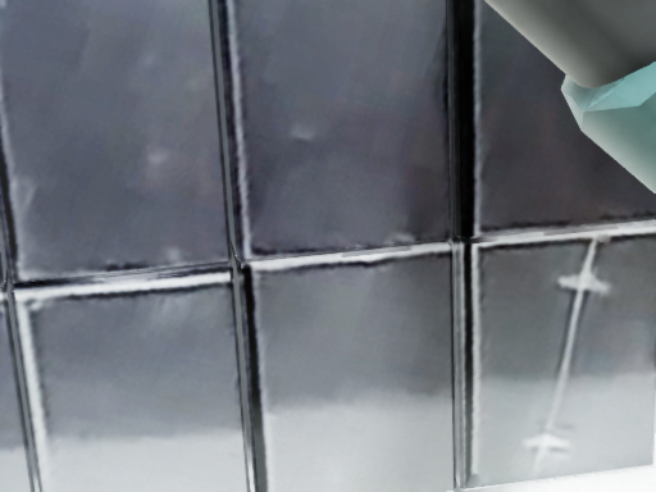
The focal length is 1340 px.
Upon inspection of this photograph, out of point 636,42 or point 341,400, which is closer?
point 636,42

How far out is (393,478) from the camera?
48.3 centimetres

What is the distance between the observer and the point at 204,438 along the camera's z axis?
465 mm

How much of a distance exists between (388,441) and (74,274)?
127 millimetres

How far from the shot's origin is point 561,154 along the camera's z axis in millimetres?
450

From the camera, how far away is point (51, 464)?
458 mm

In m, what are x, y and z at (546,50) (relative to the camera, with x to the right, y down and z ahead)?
(0.025, -0.022, 0.151)

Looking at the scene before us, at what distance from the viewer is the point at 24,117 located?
41.6 cm

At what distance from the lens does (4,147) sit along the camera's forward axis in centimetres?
41.8

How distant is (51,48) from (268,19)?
6.7 cm

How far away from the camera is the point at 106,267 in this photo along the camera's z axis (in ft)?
1.434

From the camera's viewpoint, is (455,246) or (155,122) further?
(455,246)

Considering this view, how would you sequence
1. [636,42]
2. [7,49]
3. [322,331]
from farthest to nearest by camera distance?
[322,331] > [7,49] > [636,42]

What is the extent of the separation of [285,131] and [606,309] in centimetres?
13.4

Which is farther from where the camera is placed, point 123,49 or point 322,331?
point 322,331

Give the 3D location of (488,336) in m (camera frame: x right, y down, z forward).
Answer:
(0.056, 0.032, 0.469)

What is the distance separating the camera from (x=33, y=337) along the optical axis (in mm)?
441

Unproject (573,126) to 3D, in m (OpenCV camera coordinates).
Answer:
(0.082, -0.040, 0.447)

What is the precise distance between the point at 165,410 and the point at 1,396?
0.055 meters

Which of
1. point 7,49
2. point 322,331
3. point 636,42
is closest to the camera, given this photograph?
point 636,42

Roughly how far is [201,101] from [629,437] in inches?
7.98

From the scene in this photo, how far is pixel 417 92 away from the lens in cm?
43.4

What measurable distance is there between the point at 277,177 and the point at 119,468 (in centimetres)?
11.7
